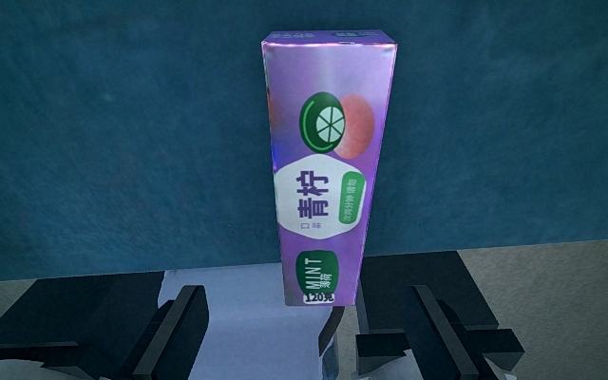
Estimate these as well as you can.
1. Compute the depth of the purple toothpaste box at pixel (317,89) in camera coordinates. Measure in inches.
4.7
2. Compute the depth of pixel (450,260) in camera coordinates. Measure in inches.
14.6
3. Compute the depth of pixel (393,351) in camera coordinates. Measure in inches.
11.6
